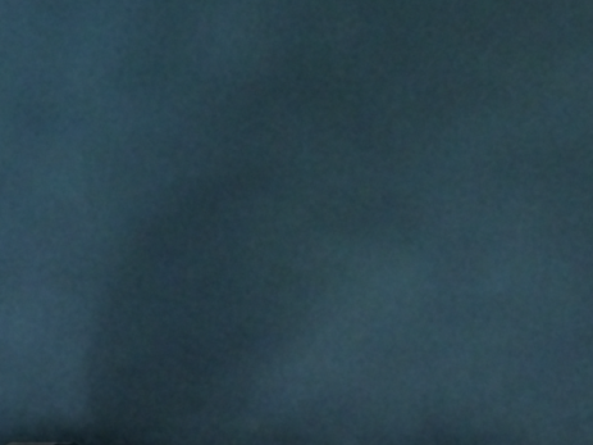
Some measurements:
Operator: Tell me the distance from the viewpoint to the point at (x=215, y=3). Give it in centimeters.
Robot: 9.6 centimeters.
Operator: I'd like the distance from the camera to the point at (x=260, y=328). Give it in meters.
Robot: 0.111 meters.
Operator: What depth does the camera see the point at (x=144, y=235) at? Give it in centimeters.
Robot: 10.7 centimeters.
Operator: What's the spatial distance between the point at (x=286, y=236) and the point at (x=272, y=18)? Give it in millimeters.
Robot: 23 millimeters.
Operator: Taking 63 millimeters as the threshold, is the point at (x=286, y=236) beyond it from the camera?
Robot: Yep.
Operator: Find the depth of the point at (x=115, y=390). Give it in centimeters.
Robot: 11.7 centimeters.
